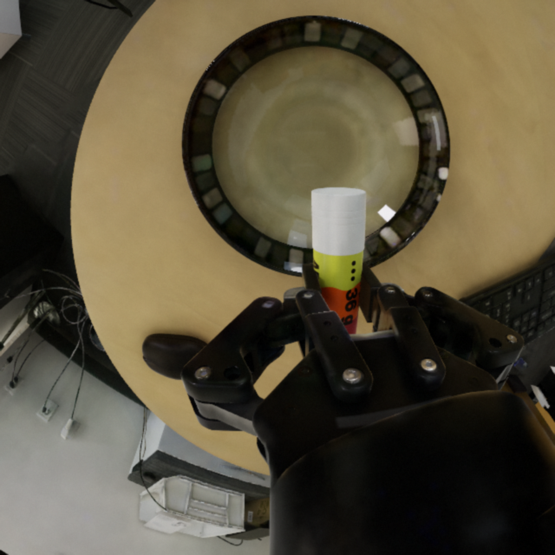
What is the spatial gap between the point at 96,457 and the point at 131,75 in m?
1.51

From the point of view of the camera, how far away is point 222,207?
206mm

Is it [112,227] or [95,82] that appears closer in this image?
[112,227]

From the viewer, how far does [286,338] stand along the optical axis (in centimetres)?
12.6

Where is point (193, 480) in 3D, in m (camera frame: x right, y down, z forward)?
(-0.332, 0.806, 0.860)

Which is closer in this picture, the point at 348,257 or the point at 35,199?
the point at 348,257

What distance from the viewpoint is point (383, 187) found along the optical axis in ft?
0.72

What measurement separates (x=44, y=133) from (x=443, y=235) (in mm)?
1421

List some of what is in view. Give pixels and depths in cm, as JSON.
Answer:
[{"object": "white bin", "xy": [225, 513], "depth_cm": 80.8}, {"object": "bowl", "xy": [255, 134], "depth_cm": 21.0}]

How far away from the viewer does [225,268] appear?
279 millimetres

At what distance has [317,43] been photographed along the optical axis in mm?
152

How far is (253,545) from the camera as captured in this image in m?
1.04

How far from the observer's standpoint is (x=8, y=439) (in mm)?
663

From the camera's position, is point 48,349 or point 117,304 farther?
point 48,349

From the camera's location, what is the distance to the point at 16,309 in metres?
0.99

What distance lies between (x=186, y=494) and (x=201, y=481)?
0.288 feet

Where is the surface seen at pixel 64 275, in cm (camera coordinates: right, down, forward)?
(-103.2, -1.1, 107.1)

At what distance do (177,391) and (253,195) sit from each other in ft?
1.00
